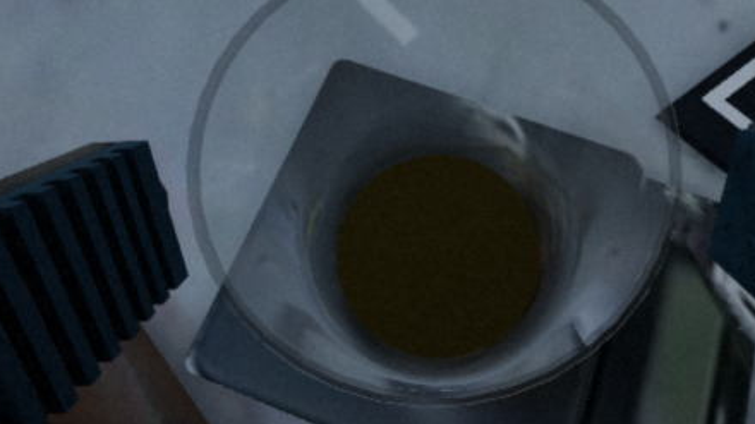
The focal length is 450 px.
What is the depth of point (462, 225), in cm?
14.7
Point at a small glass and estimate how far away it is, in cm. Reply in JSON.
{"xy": [450, 234], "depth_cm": 14.6}
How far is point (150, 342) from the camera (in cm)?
17.3
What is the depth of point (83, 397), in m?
0.15
